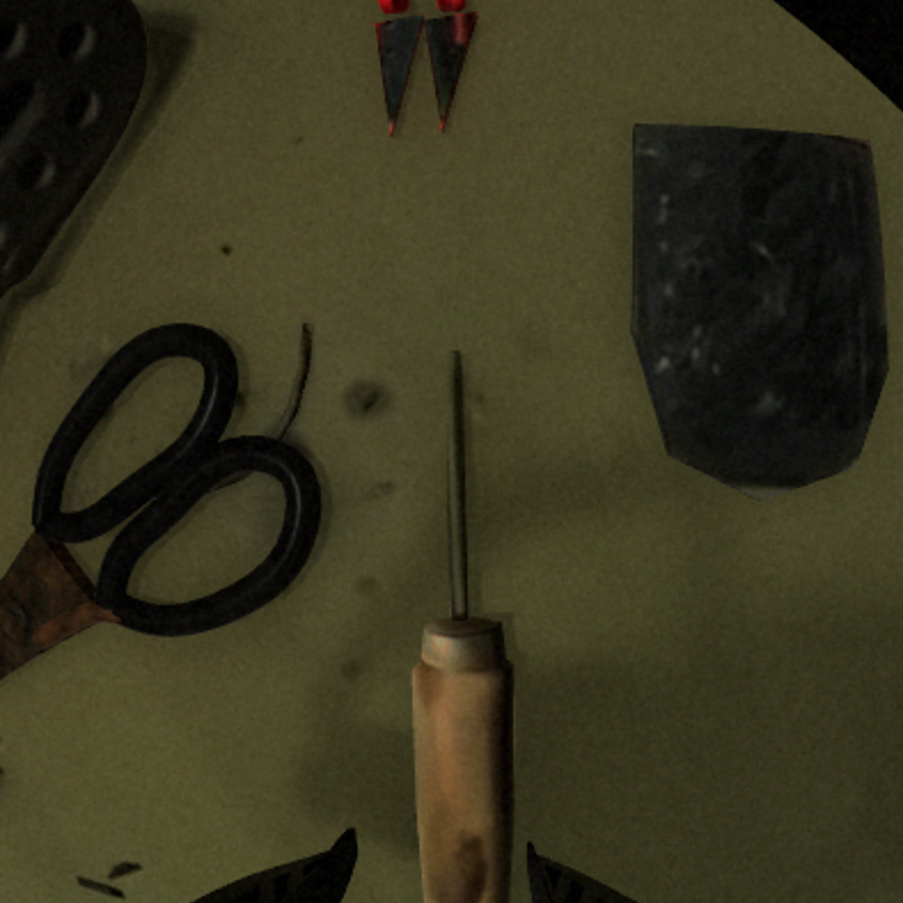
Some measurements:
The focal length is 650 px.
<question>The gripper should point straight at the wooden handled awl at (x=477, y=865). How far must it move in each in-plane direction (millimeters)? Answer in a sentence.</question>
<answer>To face the wooden handled awl head-on, the hand should translate 8mm to the right and 16mm down.</answer>
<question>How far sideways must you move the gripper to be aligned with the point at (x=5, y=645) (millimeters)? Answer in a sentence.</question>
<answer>Relative to the jaws, the side-to-side position of the point at (x=5, y=645) is 139mm to the left.</answer>
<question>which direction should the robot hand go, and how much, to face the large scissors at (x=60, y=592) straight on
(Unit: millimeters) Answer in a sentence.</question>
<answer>Aiming the tool tip at the large scissors at (x=60, y=592) without moving forward requires 111mm to the left and 42mm up.</answer>
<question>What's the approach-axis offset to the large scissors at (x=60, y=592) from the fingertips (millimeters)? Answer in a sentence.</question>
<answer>The along-axis distance from the fingertips to the large scissors at (x=60, y=592) works out to 38mm.</answer>
